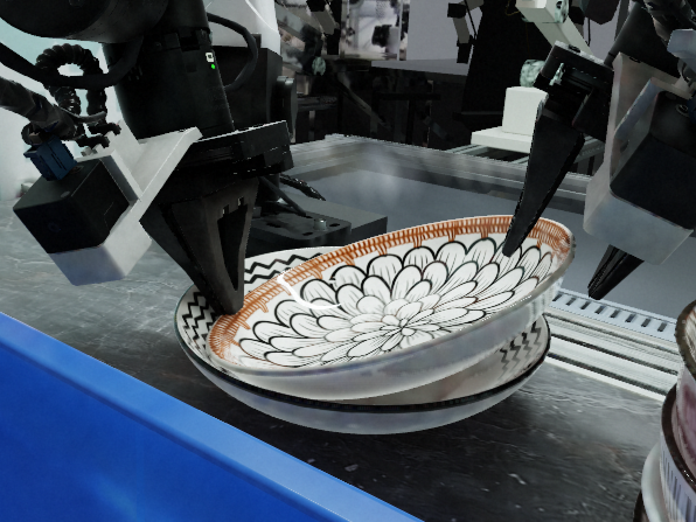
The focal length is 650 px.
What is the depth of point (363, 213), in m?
0.638
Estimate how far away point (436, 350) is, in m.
0.264
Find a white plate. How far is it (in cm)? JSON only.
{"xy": [453, 322], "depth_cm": 35.5}
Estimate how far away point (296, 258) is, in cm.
44.8
